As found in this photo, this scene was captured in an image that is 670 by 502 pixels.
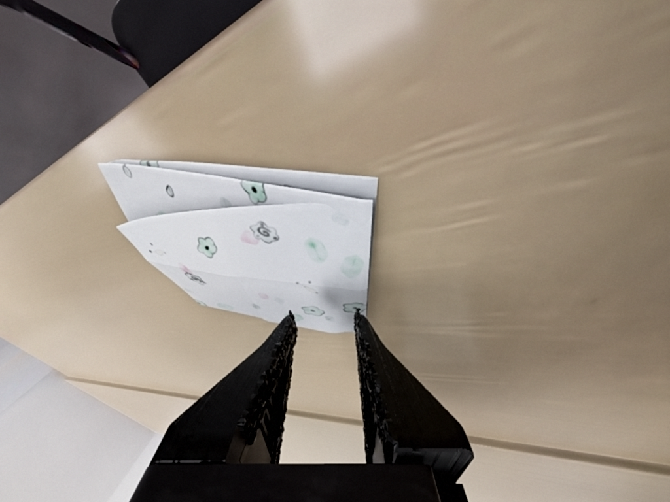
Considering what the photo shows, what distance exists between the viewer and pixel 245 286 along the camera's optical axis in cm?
18.4

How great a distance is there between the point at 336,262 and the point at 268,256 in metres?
0.046

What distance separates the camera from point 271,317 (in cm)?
21.7

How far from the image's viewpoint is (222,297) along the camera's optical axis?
8.34 inches

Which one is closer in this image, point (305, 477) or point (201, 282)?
point (305, 477)

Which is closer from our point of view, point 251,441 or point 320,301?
point 251,441

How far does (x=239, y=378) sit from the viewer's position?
8.2cm

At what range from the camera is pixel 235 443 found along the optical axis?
63mm

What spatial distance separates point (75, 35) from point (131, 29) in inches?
3.02

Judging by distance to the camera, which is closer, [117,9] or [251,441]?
[251,441]

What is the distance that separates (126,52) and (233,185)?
0.470 m

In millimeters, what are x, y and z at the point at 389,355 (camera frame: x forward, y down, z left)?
(94, 42, -22)

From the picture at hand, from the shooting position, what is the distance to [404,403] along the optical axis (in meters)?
0.071

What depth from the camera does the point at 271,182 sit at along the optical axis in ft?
0.447

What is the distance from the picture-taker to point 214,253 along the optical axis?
164 mm

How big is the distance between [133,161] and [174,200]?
33 millimetres

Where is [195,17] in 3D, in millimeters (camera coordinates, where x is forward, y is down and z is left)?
(342, -339, 202)
